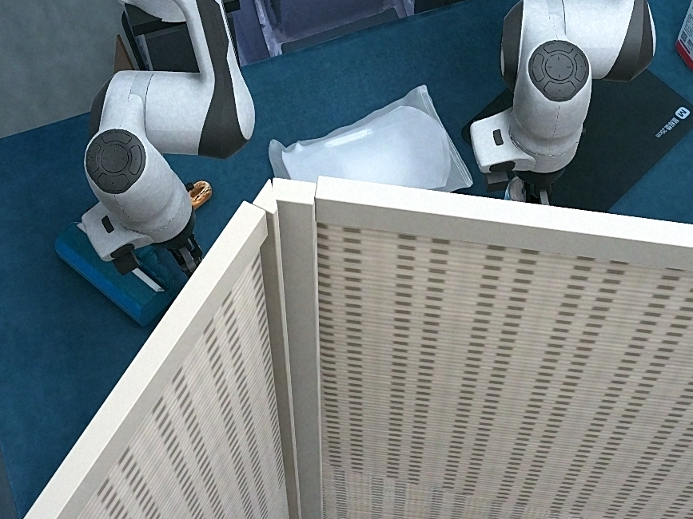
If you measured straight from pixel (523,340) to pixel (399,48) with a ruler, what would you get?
around 3.7 ft
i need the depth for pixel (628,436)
around 3.9 ft
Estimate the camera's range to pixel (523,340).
around 3.3 ft
